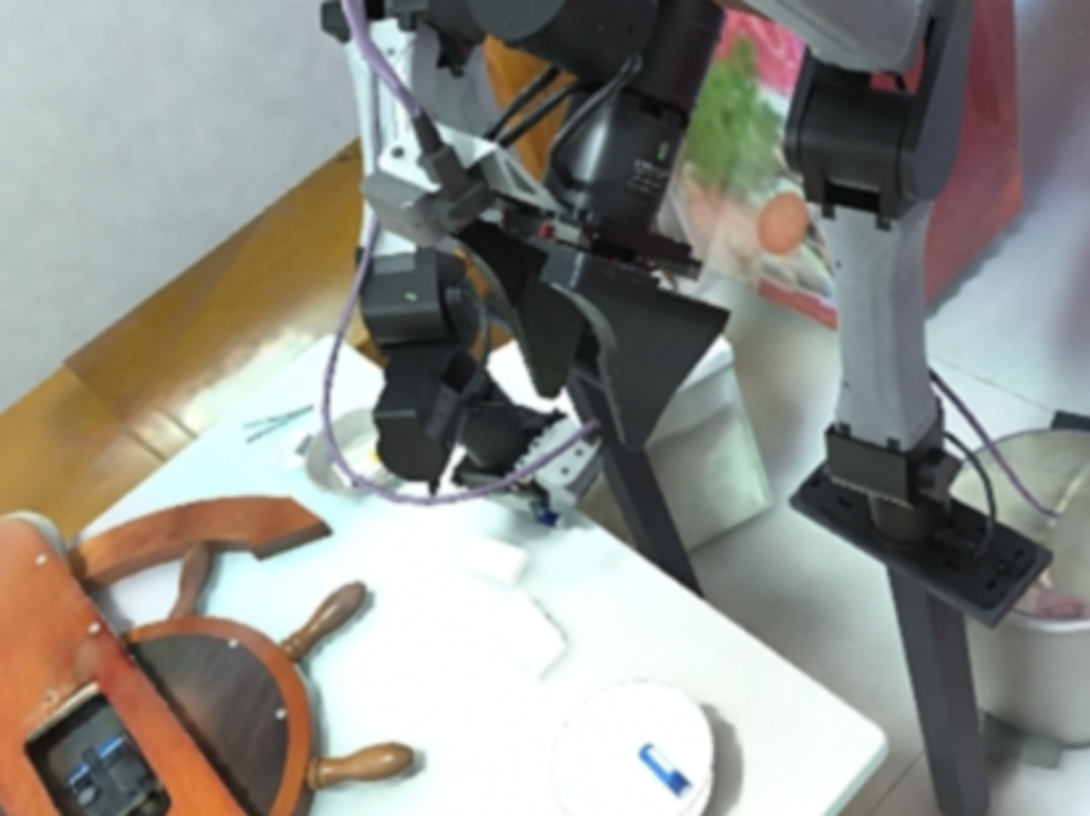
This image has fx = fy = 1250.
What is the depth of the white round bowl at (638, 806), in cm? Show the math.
Actual span: about 12.0 cm
Edge pixels: (550, 763), (712, 763)
Span in the image = 712 - 550 = 162 px
Distance = focal length * actual span / span in the image = 1250 * 12.0 / 162 = 92.6 cm
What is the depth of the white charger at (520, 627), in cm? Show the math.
Actual span: about 6.9 cm
Edge pixels: (500, 604), (552, 662)
Span in the image = sqrt((552 - 500)^2 + (662 - 604)^2) = 78 px
Distance = focal length * actual span / span in the image = 1250 * 6.9 / 78 = 110.6 cm
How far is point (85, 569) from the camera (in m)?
1.235
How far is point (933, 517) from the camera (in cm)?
98.4
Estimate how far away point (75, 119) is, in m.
2.004
